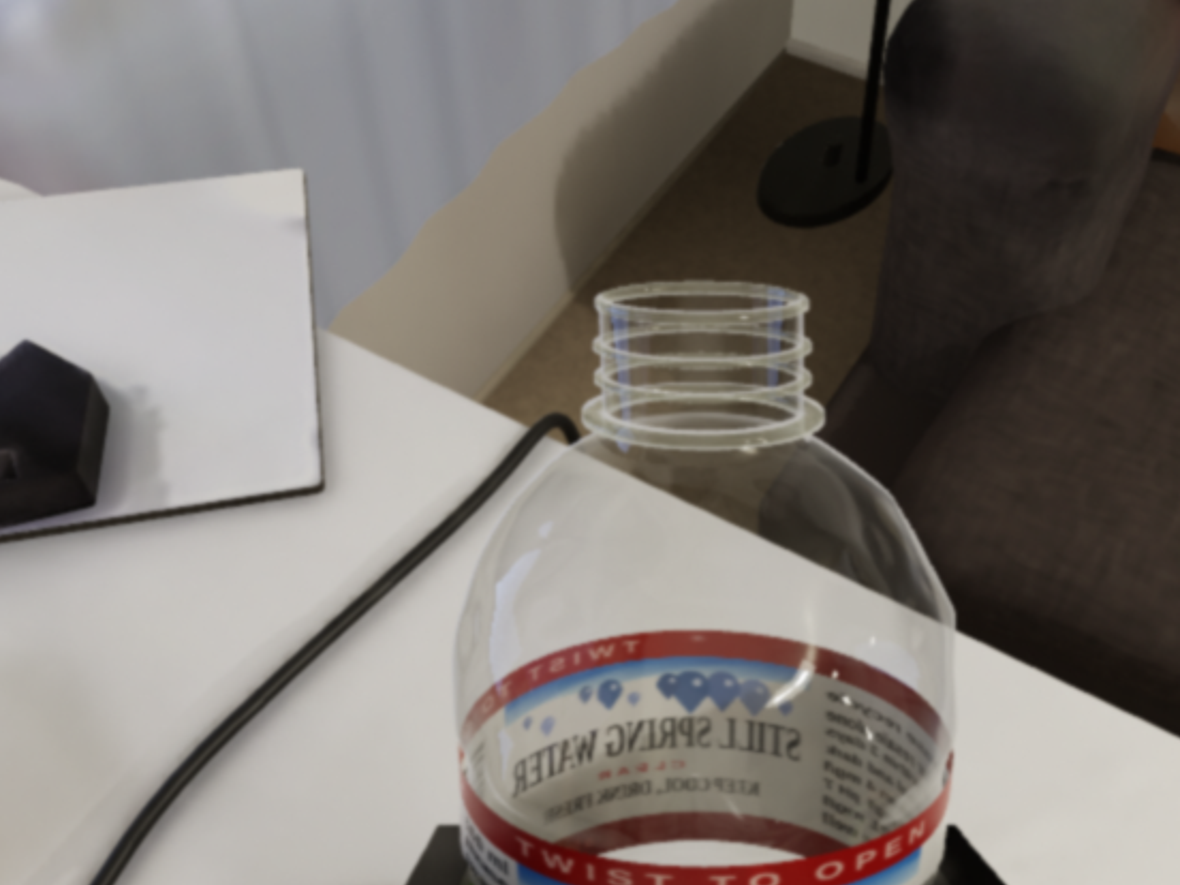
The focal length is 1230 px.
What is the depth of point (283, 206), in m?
0.579
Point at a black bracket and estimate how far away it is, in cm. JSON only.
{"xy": [3, 441], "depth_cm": 46.7}
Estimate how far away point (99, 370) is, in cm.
51.7
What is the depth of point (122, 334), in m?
0.530
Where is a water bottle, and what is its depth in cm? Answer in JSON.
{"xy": [792, 826], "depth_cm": 13.1}
